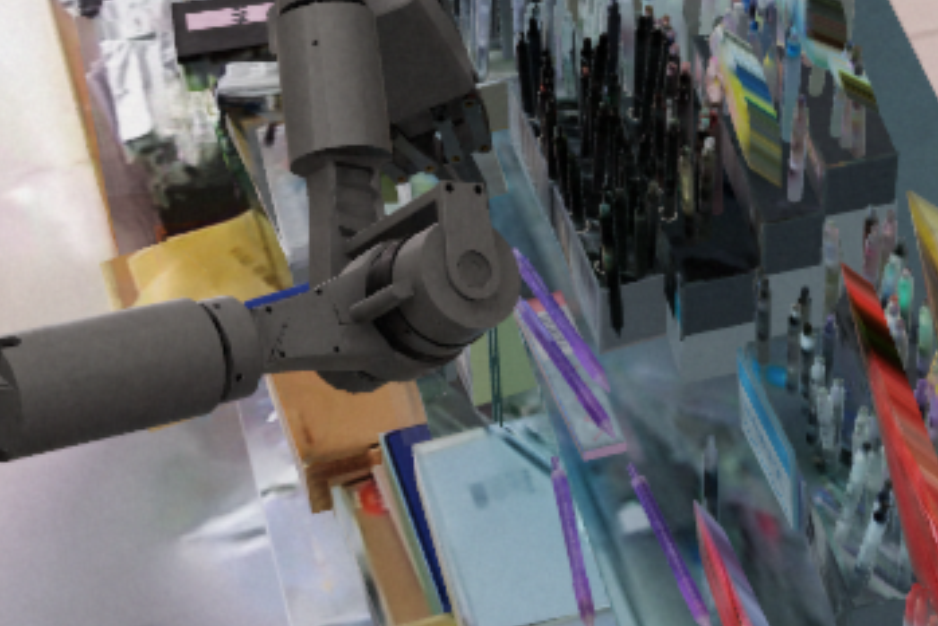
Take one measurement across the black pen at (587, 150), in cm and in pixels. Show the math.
Physical size ≈ 25.6 cm
Edges: (527, 5), (664, 335)
Size in pixels = √((664 - 527)² + (335 - 5)²) = 357 px
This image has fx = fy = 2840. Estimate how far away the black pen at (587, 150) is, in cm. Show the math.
Distance = focal length · physical size / size in pixels = 2840 · 25.6 / 357 = 203.7 cm
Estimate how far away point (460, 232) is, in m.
1.447
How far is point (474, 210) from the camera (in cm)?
145.7
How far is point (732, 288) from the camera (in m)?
1.937
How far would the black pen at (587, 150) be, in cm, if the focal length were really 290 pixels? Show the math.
Distance = focal length · physical size / size in pixels = 290 · 25.6 / 357 = 20.8 cm
